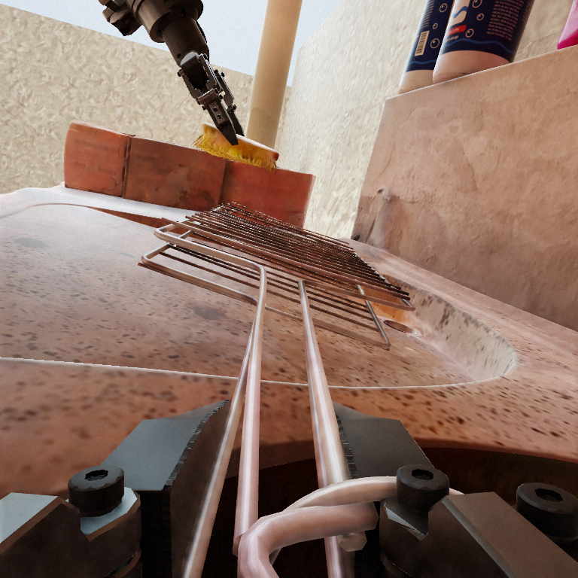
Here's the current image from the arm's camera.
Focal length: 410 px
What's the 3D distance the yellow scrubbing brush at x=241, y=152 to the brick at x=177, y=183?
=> 303 mm
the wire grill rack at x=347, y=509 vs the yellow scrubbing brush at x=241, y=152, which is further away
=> the yellow scrubbing brush
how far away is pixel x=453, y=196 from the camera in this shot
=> 556 mm
